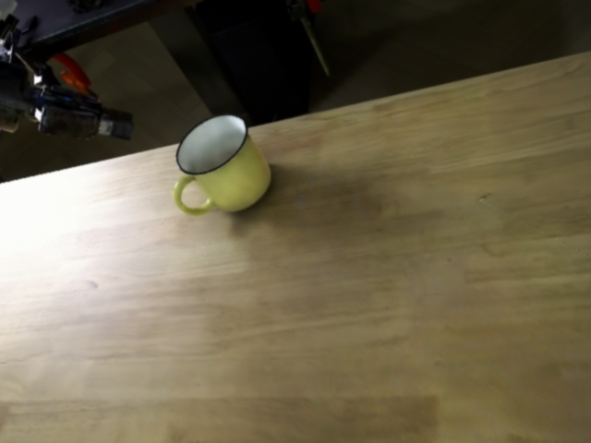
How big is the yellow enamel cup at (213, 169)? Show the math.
Physical size ≈ 11.4 cm
Opposite edges: (172, 190), (258, 147)
Size in the image = sqrt((258 - 172)^2 + (190 - 147)^2) = 96 px
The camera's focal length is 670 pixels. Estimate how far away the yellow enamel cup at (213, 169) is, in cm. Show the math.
Distance = focal length * physical size / size in the image = 670 * 11.4 / 96 = 79.6 cm
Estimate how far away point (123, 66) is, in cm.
267.0
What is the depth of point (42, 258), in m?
0.952
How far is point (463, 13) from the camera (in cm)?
192.7
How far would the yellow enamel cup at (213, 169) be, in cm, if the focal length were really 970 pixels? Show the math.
Distance = focal length * physical size / size in the image = 970 * 11.4 / 96 = 115.2 cm
